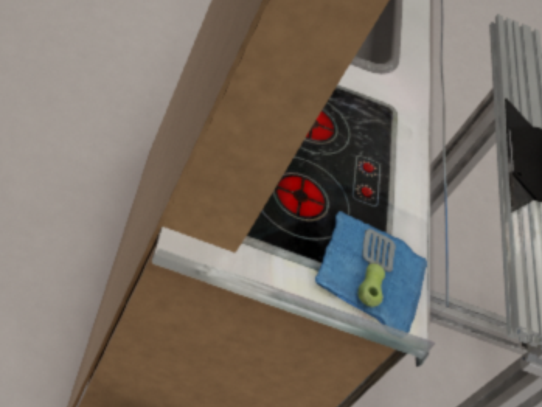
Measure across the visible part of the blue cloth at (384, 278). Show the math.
Real size: about 10.6 cm
Endpoints: (325, 250), (420, 295)
Apparent size = sqrt((420 - 325)^2 + (295 - 250)^2) = 105 px
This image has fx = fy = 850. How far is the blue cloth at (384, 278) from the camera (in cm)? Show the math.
Distance = focal length * real size / apparent size = 850 * 10.6 / 105 = 85.8 cm
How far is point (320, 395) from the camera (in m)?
0.927
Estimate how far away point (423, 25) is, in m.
1.126
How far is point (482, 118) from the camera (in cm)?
117.6
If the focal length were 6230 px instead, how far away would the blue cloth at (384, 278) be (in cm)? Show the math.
Distance = focal length * real size / apparent size = 6230 * 10.6 / 105 = 628.9 cm
